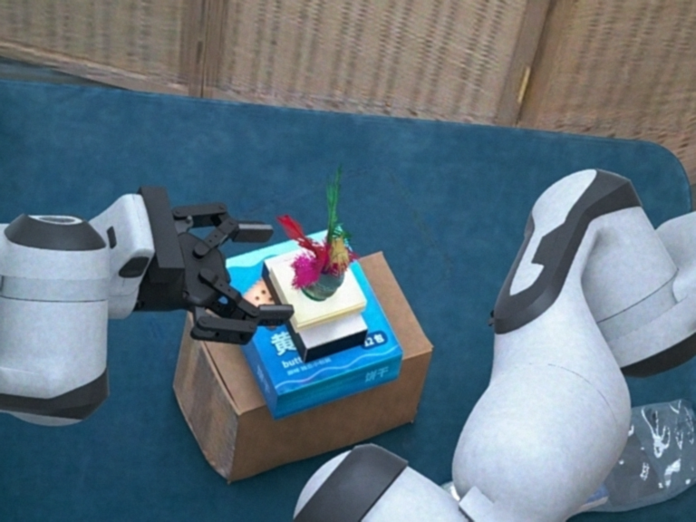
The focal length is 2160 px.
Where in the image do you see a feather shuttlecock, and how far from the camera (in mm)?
(325, 281), 2107 mm

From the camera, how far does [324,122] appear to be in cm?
256.3

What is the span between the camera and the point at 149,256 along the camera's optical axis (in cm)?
195.7

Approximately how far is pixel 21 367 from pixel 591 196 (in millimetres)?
511

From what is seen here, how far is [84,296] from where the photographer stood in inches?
73.71

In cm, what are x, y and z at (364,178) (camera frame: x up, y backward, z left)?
(9.7, -252.8, -2.0)

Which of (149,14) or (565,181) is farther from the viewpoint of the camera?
(149,14)

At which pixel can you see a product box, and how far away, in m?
(306, 346), 2.120 m

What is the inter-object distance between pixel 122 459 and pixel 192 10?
1.125 m

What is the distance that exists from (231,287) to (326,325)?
13.2 centimetres

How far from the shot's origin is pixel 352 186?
8.267ft

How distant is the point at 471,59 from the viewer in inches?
120.70

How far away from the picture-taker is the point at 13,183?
246.5cm

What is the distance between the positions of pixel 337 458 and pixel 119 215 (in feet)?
1.657

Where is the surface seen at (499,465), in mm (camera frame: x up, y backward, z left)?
(-144, -1516, -107)

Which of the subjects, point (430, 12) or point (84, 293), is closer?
point (84, 293)

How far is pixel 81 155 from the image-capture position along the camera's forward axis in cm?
249.6

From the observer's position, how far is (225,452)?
88.80 inches

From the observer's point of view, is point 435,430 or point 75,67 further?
point 75,67
